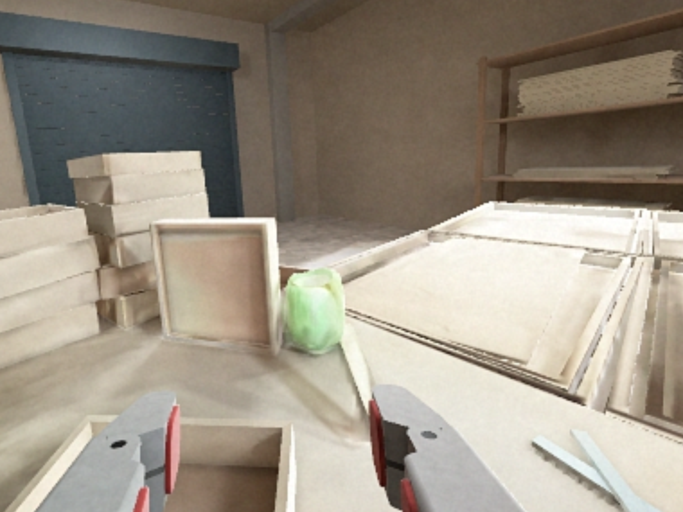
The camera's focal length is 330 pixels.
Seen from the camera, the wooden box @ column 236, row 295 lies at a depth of 51 cm.
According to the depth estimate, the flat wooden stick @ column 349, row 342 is 54 cm from the camera.
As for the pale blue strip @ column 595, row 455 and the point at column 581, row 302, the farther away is the point at column 581, row 302.
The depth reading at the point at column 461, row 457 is 14 cm.
